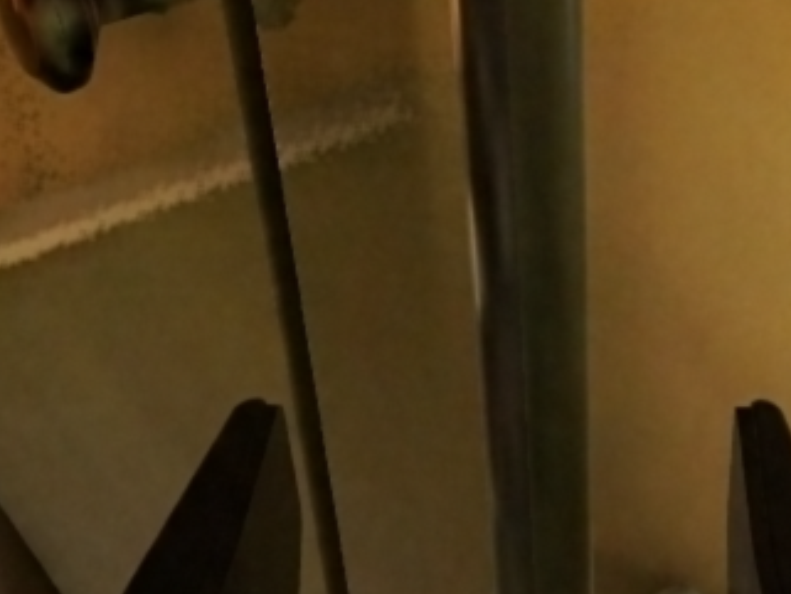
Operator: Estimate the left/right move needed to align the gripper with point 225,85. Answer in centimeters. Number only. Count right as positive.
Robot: -6.2
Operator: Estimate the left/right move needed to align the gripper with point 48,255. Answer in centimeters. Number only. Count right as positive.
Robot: -15.9
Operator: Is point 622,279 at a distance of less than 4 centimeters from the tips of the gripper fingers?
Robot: no
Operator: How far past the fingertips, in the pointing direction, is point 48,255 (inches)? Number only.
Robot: 10.7
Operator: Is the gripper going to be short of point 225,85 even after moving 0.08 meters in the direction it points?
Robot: yes
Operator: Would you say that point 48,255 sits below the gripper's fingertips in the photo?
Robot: no
